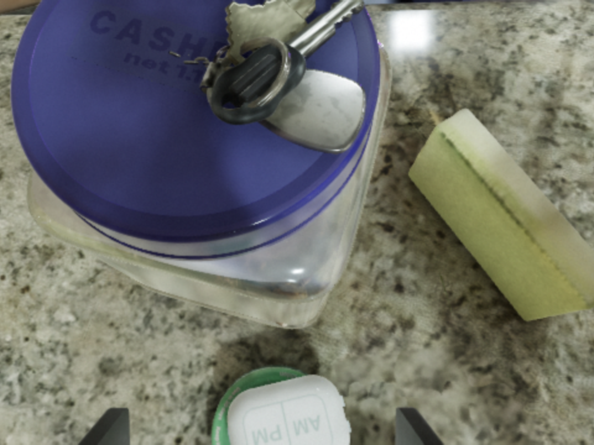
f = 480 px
Q1. Checking alignment with the pale yellow sponge at (x=469, y=189): does the arm go left or right?
A1. right

Q2. Checking alignment with the spot at (x=480, y=308): does the arm go left or right?
A2. right

Q3. Checking alignment with the spot at (x=399, y=116): does the arm go left or right?
A3. right

